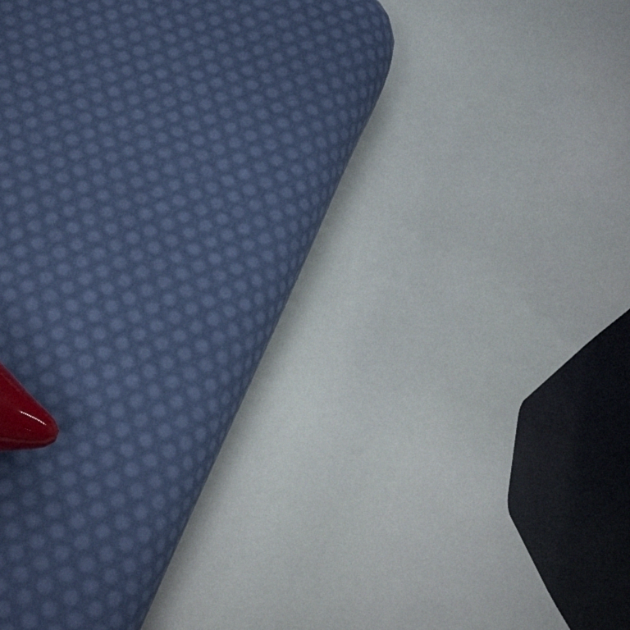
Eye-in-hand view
Question: How far does the point at (x=212, y=600) sit from the gripper fingertips?
Answer: 20 cm

Question: The point at (x=567, y=155) — depth?
Answer: 36 cm

Question: Exercise: find the lateral displacement from the fingertips to the point at (x=567, y=155).
Answer: 13 cm to the right

Question: How far is the point at (x=426, y=429) from my fingertips?
Answer: 23 cm

